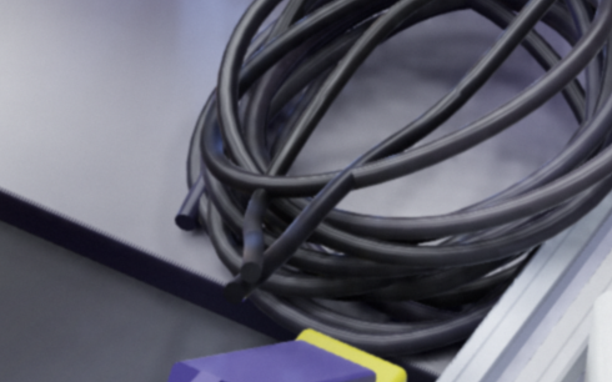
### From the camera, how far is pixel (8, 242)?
Approximately 730 millimetres.

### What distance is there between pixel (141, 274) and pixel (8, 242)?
Around 40 millimetres.

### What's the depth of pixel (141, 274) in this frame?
Somewhere near 716 millimetres.

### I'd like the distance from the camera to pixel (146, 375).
It's roughly 692 millimetres from the lens.

